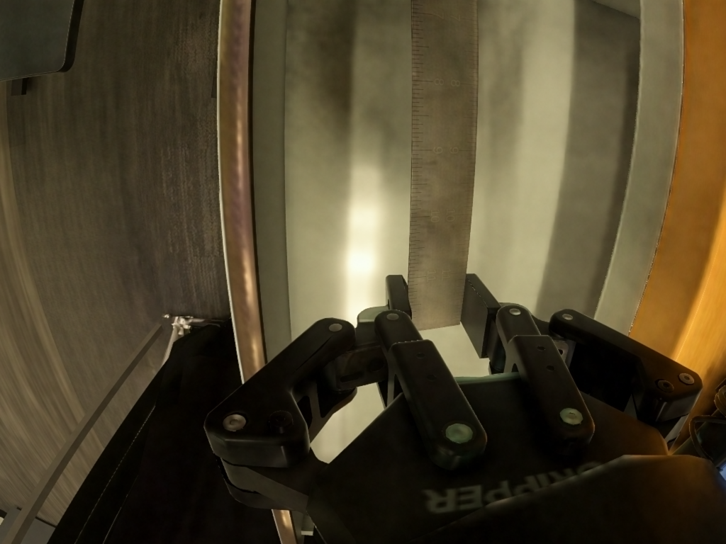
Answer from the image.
is the metal ruler @ 439,173 further away than 30 cm from cam
nope
I'd like the distance from the camera to the surface at 244,350.
20.9 cm
Compare the depth of the surface at 68,302 and the surface at 281,278; which is closer to the camera?
the surface at 281,278
Range to the surface at 275,72?
19.4 cm
From the viewpoint of this shot, is the surface at 137,237 under 260 cm away?
yep
What's the distance from my viewpoint to the surface at 170,6?
81.3 cm
